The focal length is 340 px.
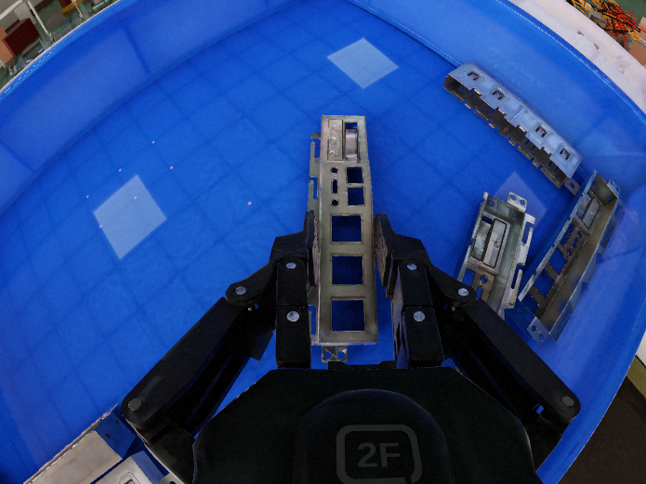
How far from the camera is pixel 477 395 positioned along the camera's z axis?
0.069 meters

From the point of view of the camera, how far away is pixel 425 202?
193 millimetres

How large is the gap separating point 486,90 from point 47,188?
0.334 m

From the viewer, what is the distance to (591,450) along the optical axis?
0.314 metres

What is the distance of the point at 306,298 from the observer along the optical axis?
0.349 ft

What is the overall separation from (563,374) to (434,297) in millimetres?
80

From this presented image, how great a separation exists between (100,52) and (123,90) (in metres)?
0.041

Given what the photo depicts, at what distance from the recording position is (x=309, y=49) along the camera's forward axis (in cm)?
23.8

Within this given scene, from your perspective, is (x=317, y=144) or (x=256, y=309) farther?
(x=317, y=144)

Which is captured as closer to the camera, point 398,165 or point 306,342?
point 306,342

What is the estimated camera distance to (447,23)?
21.3 centimetres

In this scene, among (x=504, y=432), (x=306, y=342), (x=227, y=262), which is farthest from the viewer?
(x=227, y=262)

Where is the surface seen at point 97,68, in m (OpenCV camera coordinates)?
(-0.165, -0.124, 0.187)

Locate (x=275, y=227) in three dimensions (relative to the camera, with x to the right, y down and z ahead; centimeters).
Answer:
(-2.6, -0.8, 18.8)

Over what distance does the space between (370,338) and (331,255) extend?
4.1 cm

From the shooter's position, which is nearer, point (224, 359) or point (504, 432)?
point (504, 432)

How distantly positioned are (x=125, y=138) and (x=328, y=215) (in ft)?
0.545

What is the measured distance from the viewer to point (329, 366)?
0.083m

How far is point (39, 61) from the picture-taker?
0.149m

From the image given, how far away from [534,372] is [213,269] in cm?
15.8

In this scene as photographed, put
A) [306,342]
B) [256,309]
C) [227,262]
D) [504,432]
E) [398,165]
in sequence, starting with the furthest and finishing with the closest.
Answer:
[398,165], [227,262], [256,309], [306,342], [504,432]

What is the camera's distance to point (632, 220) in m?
0.149

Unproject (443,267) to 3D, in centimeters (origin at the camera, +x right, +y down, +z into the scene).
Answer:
(6.7, 1.4, 17.9)
